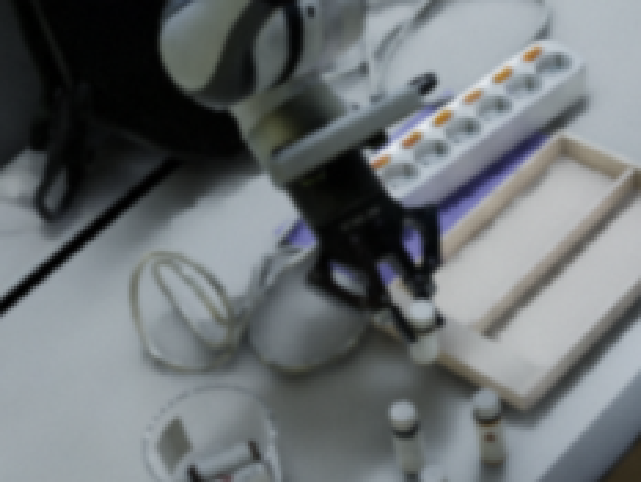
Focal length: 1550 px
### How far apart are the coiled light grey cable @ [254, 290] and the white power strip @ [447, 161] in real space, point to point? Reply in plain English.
The vector from the coiled light grey cable @ [254, 290] to the white power strip @ [447, 161] has a length of 0.23 metres.

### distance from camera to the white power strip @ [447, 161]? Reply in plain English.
The distance from the camera to the white power strip @ [447, 161] comes out to 1.54 metres.

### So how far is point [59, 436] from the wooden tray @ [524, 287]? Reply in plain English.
The straight-line distance between point [59, 436] and the wooden tray @ [524, 287] is 0.46 metres.

